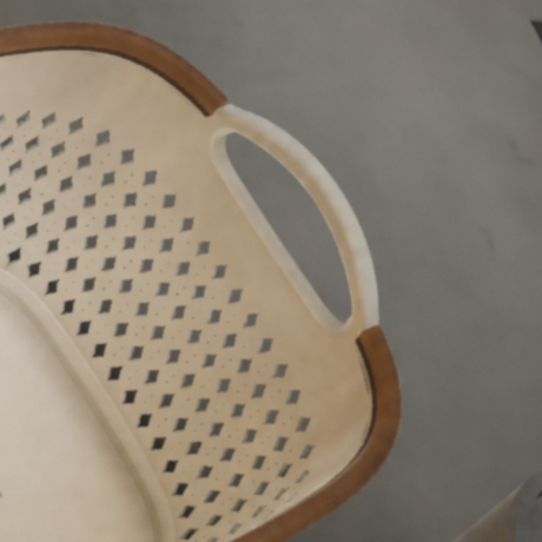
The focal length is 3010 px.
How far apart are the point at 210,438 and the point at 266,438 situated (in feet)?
0.113

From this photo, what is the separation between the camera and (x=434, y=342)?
57.68 inches

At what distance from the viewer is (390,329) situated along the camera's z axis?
1.454 metres

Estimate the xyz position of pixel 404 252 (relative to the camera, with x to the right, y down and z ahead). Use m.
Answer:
(0.066, -0.009, 1.489)

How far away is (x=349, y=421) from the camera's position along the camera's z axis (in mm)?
1216

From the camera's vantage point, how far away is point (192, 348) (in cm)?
128.5

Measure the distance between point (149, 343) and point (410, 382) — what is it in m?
0.187

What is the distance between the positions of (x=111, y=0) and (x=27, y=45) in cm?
27.3

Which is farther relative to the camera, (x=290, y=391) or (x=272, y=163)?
(x=272, y=163)

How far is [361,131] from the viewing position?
59.89 inches

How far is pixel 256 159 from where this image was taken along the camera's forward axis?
4.817 feet

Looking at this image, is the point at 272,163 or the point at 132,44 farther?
the point at 272,163

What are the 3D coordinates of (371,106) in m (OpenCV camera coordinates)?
(0.051, -0.084, 1.536)

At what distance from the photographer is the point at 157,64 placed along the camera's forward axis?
48.88 inches

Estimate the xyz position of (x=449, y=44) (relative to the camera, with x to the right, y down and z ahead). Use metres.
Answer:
(0.095, -0.120, 1.598)

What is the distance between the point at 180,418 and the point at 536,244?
0.907 ft

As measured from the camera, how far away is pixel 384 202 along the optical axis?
4.926 ft

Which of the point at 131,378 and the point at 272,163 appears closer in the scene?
the point at 131,378

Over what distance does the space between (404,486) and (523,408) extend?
0.329ft

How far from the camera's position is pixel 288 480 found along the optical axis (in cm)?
124.0

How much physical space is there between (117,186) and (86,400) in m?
0.099
